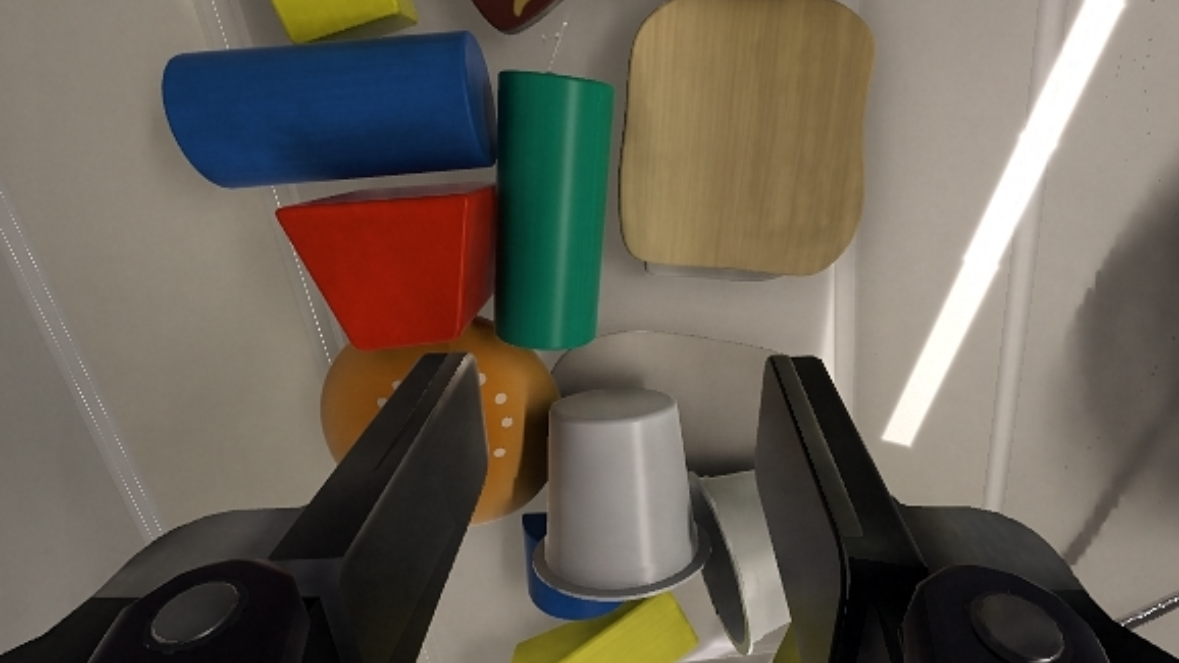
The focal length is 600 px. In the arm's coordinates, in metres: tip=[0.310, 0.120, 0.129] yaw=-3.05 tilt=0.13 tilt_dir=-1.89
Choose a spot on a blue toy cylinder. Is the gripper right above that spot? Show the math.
Blue toy cylinder: pixel (423, 90)
Where the gripper would land: (623, 269)
Offset right in the picture ≈ -0.041 m
Offset up in the picture ≈ 0.045 m
Picture right, in the arm's axes = (cos(yaw), sin(yaw)) = (cos(-3.05), sin(-3.05)) = (-0.996, -0.091)
Picture up, in the arm's axes = (-sin(yaw), cos(yaw)) = (0.091, -0.996)
Move = offset right × picture right + offset up × picture up = -0.041 × (-0.996, -0.091) + 0.045 × (0.091, -0.996) = (0.045, -0.041) m
Goal = tip + move = (0.310, 0.120) + (0.045, -0.041) = (0.355, 0.079) m
Length of the move = √(0.045² + (-0.041)²) = 0.061 m
Lined up (within 0.02 m)? 0.061 ≥ 0.02, so no
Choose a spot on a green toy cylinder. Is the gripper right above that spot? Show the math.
Green toy cylinder: pixel (539, 215)
Where the gripper would land: (623, 269)
Offset right in the picture ≈ -0.019 m
Offset up in the picture ≈ 0.020 m
Picture right, in the arm's axes = (cos(yaw), sin(yaw)) = (cos(-3.05), sin(-3.05)) = (-0.996, -0.091)
Picture up, in the arm's axes = (-sin(yaw), cos(yaw)) = (0.091, -0.996)
Move = offset right × picture right + offset up × picture up = -0.019 × (-0.996, -0.091) + 0.020 × (0.091, -0.996) = (0.021, -0.018) m
Goal = tip + move = (0.310, 0.120) + (0.021, -0.018) = (0.331, 0.102) m
Length of the move = √(0.021² + (-0.018)²) = 0.028 m
Lined up (within 0.02 m)? 0.028 ≥ 0.02, so no
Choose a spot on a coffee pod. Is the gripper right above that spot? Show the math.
Coffee pod: pixel (635, 466)
Where the gripper would land: (623, 269)
Offset right in the picture ≈ 0.002 m
Offset up in the picture ≈ -0.040 m
Picture right, in the arm's axes = (cos(yaw), sin(yaw)) = (cos(-3.05), sin(-3.05)) = (-0.996, -0.091)
Picture up, in the arm's axes = (-sin(yaw), cos(yaw)) = (0.091, -0.996)
Move = offset right × picture right + offset up × picture up = 0.002 × (-0.996, -0.091) + (-0.040) × (0.091, -0.996) = (-0.006, 0.040) m
Goal = tip + move = (0.310, 0.120) + (-0.006, 0.040) = (0.304, 0.160) m
Length of the move = √((-0.006)² + 0.040²) = 0.040 m
Lined up (within 0.02 m)? 0.040 ≥ 0.02, so no
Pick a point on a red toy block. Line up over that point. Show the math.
Red toy block: pixel (443, 272)
Where the gripper would land: (623, 269)
Offset right in the picture ≈ -0.038 m
Offset up in the picture ≈ 0.010 m
Picture right, in the arm's axes = (cos(yaw), sin(yaw)) = (cos(-3.05), sin(-3.05)) = (-0.996, -0.091)
Picture up, in the arm's axes = (-sin(yaw), cos(yaw)) = (0.091, -0.996)
Move = offset right × picture right + offset up × picture up = -0.038 × (-0.996, -0.091) + 0.010 × (0.091, -0.996) = (0.039, -0.007) m
Goal = tip + move = (0.310, 0.120) + (0.039, -0.007) = (0.349, 0.113) m
Length of the move = √(0.039² + (-0.007)²) = 0.040 m
Lined up to begin with (within 0.02 m)? 0.040 ≥ 0.02, so no
